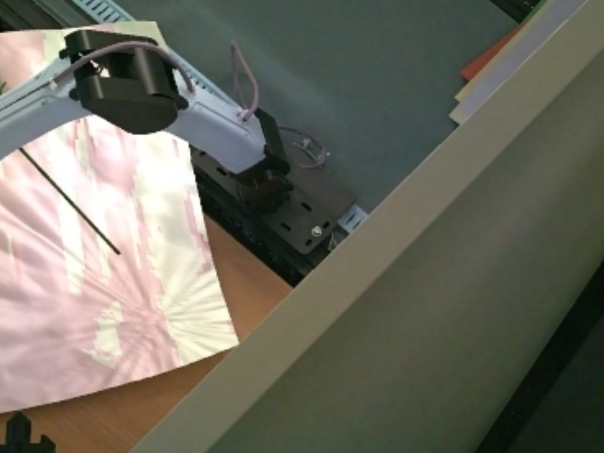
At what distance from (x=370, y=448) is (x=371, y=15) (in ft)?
3.41

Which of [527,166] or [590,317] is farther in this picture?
[590,317]

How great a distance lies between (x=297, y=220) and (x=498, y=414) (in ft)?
1.98

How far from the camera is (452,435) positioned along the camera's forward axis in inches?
91.18

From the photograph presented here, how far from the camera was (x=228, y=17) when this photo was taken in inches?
98.64

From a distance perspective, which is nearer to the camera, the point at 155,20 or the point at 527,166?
the point at 527,166

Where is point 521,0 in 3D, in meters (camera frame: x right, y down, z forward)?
(0.309, -0.318, 2.589)

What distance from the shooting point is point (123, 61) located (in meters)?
2.02

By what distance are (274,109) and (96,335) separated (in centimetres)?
41.8

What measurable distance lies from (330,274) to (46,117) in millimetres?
1020

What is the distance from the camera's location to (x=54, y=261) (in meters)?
2.29

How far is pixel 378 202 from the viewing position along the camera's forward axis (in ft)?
7.89

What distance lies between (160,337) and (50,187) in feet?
0.84

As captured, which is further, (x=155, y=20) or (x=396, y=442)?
(x=155, y=20)

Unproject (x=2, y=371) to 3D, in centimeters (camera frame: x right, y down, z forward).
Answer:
(-36.1, 17.5, 220.3)

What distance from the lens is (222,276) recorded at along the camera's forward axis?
7.607 ft

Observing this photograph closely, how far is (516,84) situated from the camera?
1.11m

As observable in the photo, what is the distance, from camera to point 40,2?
2461 mm

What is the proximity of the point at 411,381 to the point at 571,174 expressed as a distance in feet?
0.73

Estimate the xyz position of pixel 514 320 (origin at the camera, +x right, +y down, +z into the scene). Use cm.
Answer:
(22.2, 9.8, 191.7)

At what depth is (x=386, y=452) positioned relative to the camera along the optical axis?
1769 millimetres

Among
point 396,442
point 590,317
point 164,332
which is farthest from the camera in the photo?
point 590,317

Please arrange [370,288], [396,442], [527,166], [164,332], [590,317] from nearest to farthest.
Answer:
1. [370,288]
2. [527,166]
3. [396,442]
4. [164,332]
5. [590,317]
